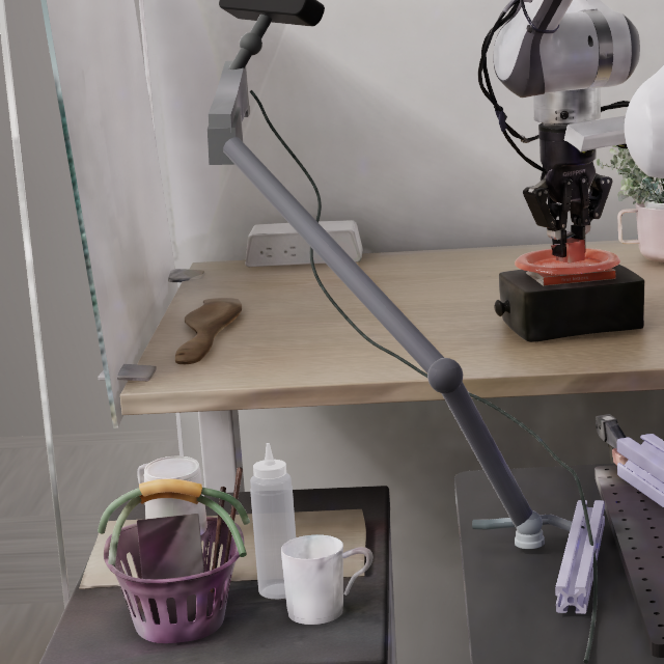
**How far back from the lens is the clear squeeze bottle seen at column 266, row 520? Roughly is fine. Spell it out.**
seven feet

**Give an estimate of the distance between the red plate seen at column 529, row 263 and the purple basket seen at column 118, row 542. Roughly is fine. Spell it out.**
two feet

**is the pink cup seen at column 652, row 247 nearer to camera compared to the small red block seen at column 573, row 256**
nope

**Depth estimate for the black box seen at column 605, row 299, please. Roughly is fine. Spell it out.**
seven feet

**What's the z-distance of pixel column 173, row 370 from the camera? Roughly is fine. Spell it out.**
seven feet

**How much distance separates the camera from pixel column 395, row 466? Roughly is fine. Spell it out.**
ten feet

